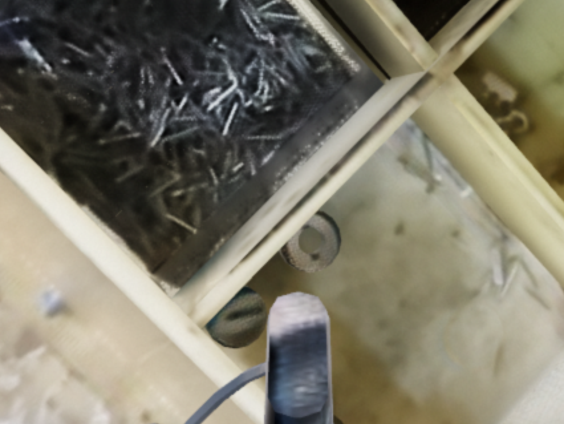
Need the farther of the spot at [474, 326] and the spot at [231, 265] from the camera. spot at [474, 326]
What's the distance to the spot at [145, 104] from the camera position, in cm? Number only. 24.8
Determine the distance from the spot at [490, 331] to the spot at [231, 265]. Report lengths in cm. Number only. 8.4
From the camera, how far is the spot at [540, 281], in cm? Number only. 28.1
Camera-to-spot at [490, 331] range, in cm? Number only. 27.9
